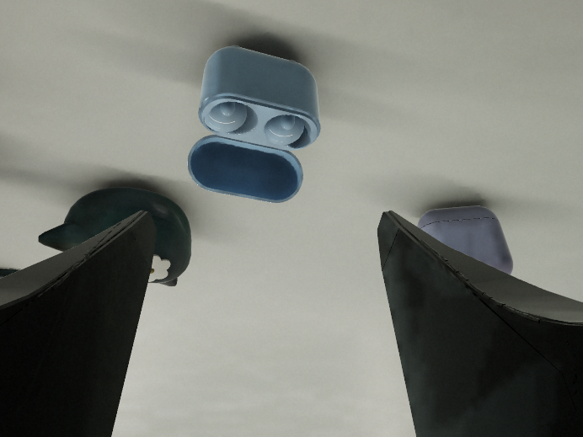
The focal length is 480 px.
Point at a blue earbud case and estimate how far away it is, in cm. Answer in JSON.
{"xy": [237, 165], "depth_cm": 19.4}
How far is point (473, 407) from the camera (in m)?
0.085
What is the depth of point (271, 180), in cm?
19.8
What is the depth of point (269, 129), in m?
0.174
